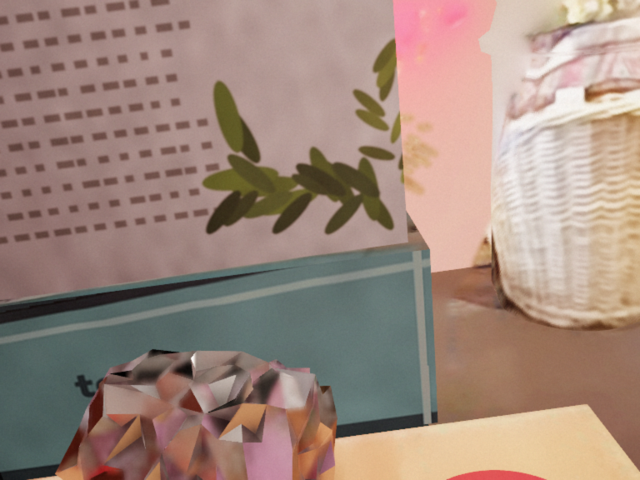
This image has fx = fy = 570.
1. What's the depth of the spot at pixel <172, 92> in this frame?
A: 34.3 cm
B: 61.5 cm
A: 34.3 cm
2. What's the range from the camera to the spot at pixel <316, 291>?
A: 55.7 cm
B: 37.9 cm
B: 37.9 cm
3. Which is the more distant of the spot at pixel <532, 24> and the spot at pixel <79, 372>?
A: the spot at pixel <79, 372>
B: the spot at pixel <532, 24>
B: the spot at pixel <532, 24>
